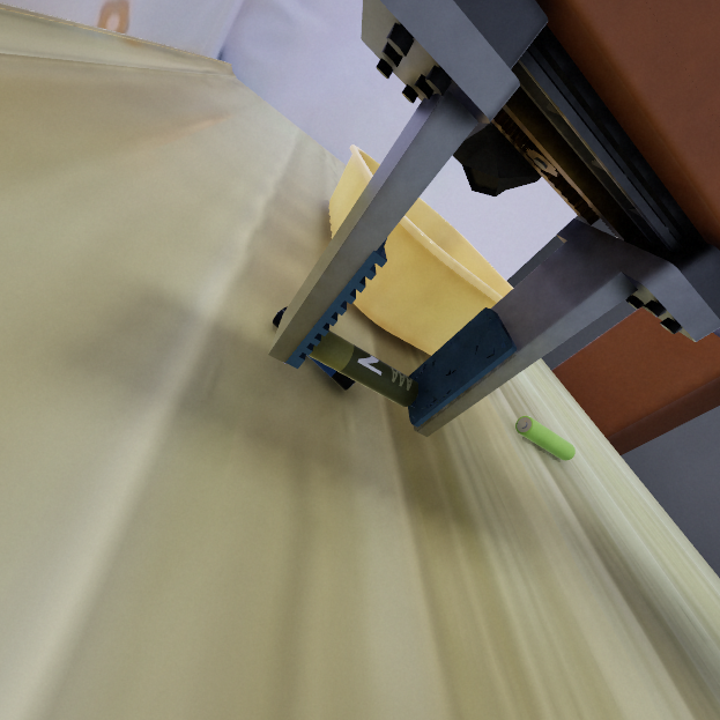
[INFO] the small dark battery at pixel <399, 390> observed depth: 11 centimetres
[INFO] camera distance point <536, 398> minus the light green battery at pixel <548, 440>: 10 centimetres
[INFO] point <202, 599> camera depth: 7 centimetres
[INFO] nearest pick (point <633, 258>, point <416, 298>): point <633, 258>
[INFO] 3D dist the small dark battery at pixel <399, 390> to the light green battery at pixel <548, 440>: 18 centimetres
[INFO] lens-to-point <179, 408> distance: 9 centimetres
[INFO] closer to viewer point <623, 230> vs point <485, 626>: point <623, 230>
